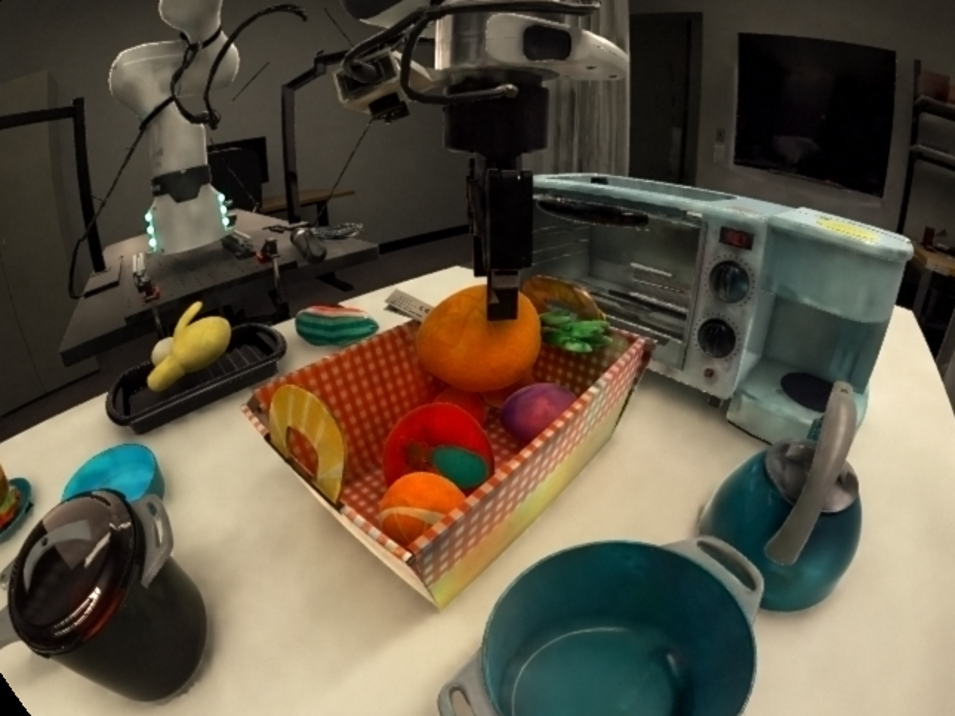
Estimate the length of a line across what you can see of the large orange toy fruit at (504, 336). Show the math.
Physical size ≈ 14.7 cm
Opposite edges: (416, 341), (604, 331)
Size in the image = √((604 - 416)² + (341 - 331)²) = 188 px
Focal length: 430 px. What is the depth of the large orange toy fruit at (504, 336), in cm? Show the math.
Depth = focal length · physical size / size in the image = 430 · 14.7 / 188 = 33.6 cm
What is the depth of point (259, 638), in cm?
18.1
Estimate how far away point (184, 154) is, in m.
0.52
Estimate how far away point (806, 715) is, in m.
0.14
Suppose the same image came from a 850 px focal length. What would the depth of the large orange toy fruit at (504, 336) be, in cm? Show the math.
Depth = focal length · physical size / size in the image = 850 · 14.7 / 188 = 66.5 cm
